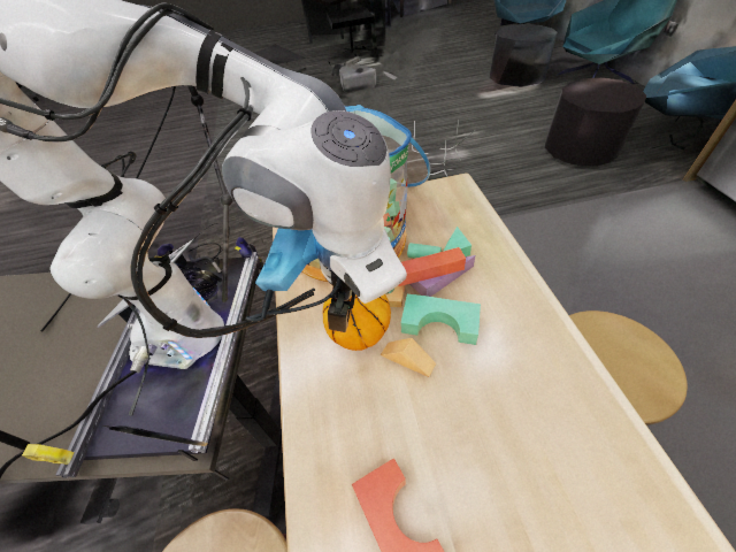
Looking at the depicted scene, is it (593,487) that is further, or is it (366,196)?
(593,487)

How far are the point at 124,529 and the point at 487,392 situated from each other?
1.578m

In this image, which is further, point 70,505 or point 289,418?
point 70,505

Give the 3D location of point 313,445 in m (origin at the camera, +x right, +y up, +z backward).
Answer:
(-0.094, -0.291, -0.629)

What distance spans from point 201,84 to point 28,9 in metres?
0.149

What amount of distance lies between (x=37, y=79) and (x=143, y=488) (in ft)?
5.538

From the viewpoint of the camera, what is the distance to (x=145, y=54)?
371 millimetres

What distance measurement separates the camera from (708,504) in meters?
1.312

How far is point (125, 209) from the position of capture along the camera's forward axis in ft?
2.077

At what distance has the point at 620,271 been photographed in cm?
202.5

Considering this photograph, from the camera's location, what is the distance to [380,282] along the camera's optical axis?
0.429 metres

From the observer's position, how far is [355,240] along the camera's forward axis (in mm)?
407

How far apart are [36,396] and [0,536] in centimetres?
112.6

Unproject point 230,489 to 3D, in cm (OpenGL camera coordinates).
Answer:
(-55.4, -85.8, -147.5)

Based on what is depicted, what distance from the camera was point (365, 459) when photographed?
0.607 metres

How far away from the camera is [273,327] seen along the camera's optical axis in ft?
6.489

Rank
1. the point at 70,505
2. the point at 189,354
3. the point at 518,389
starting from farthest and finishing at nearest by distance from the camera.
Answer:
the point at 70,505, the point at 189,354, the point at 518,389
